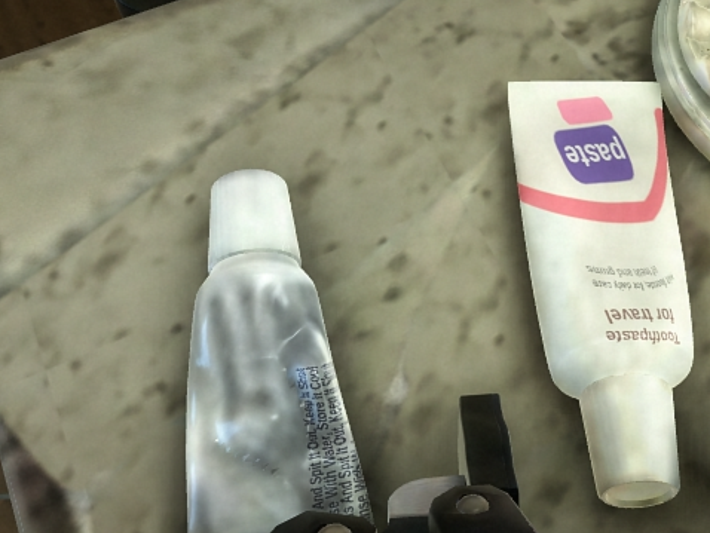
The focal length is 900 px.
The physical width of the white pink tube at (621, 306) comes out to 0.032 m.
